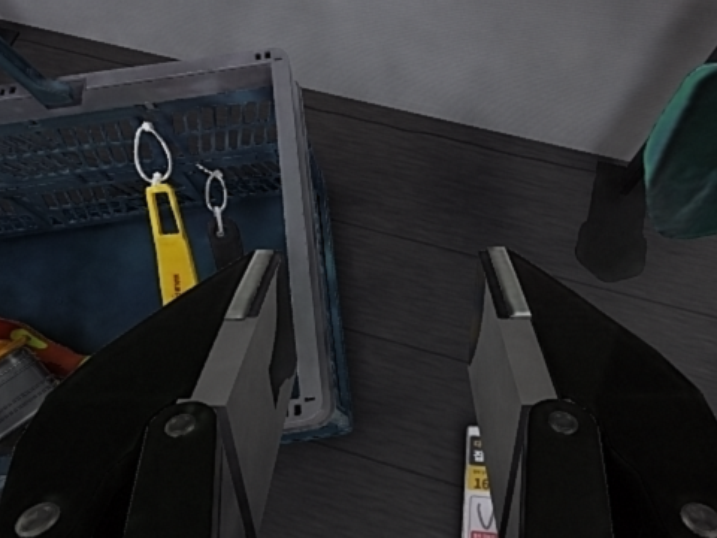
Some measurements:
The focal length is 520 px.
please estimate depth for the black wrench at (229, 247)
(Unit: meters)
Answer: ~0.358 meters
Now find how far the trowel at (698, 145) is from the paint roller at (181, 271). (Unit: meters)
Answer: ~0.279 meters
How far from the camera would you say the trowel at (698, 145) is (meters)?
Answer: ~0.186 meters
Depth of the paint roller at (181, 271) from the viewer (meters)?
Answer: ~0.328 meters
